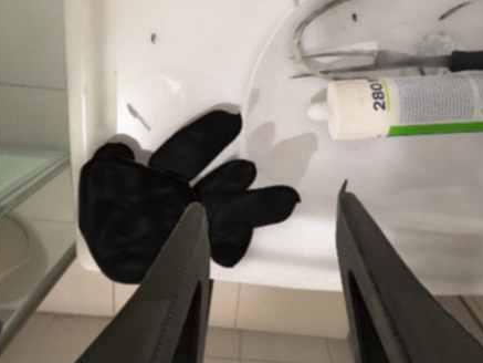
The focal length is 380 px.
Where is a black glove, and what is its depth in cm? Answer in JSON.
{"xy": [133, 198], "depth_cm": 25.1}
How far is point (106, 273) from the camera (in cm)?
26.8
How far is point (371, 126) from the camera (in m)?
0.294
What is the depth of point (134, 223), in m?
0.261
